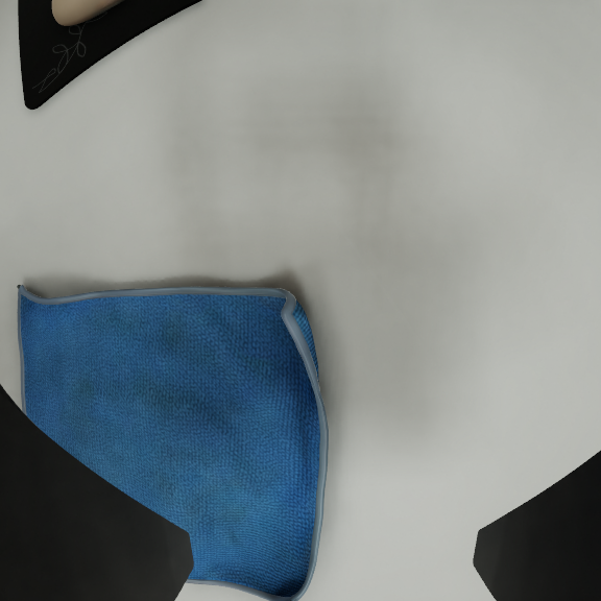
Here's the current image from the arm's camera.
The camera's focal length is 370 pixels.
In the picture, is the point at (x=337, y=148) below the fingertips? No.
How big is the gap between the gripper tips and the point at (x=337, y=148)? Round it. About 6 inches.
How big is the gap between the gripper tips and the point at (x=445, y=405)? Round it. About 4 inches.
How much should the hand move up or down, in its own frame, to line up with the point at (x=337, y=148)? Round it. Up: 6 inches.
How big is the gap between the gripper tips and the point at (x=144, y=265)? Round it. About 6 inches.
